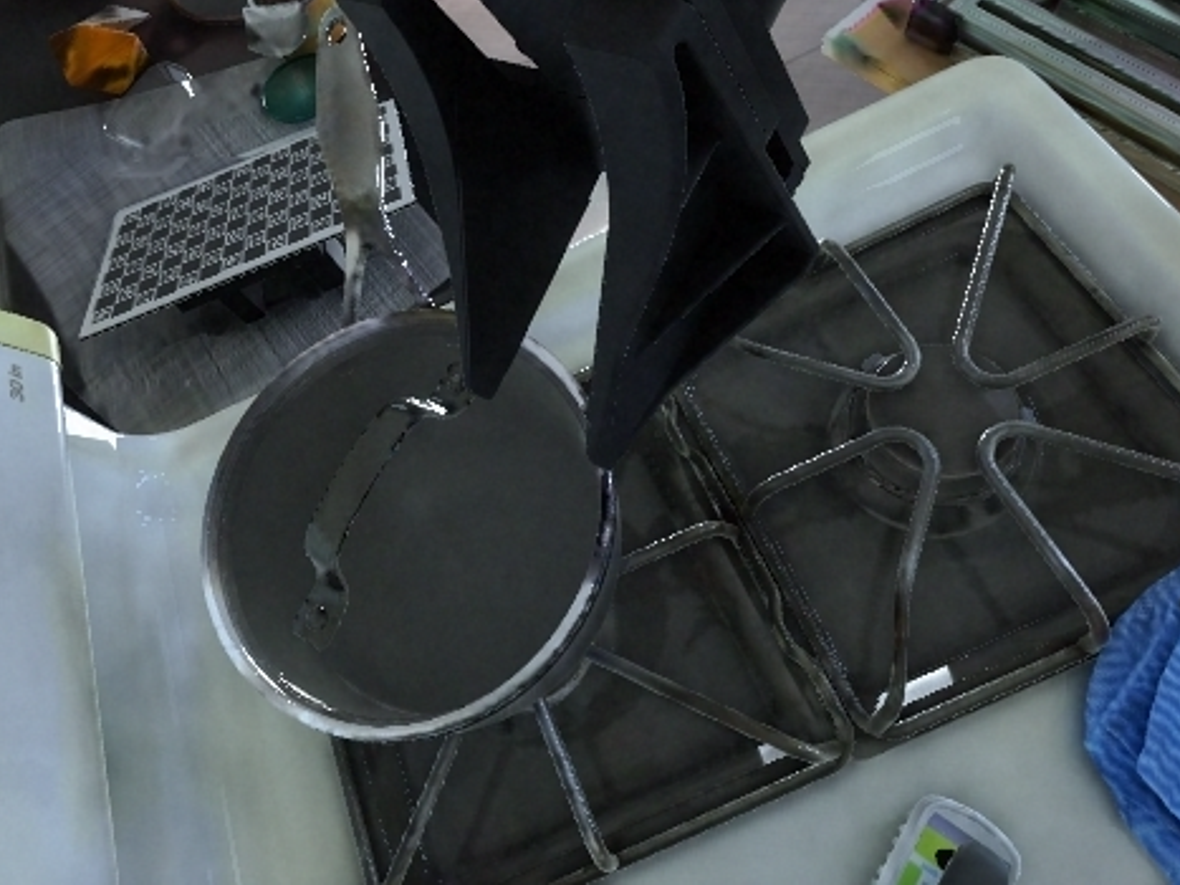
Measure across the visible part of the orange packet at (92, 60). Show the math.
Physical size ≈ 8.5 cm
Edge pixels: (63, 75), (138, 38)
Apparent size = √((138 − 63)² + (75 − 38)²) = 84 px
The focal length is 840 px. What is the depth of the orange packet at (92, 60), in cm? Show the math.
Depth = focal length × physical size ÷ apparent size = 840 × 8.5 ÷ 84 = 85.0 cm
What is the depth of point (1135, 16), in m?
0.571
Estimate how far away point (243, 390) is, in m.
0.715
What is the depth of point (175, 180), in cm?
84.4
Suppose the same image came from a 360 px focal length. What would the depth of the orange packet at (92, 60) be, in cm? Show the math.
Depth = focal length × physical size ÷ apparent size = 360 × 8.5 ÷ 84 = 36.4 cm
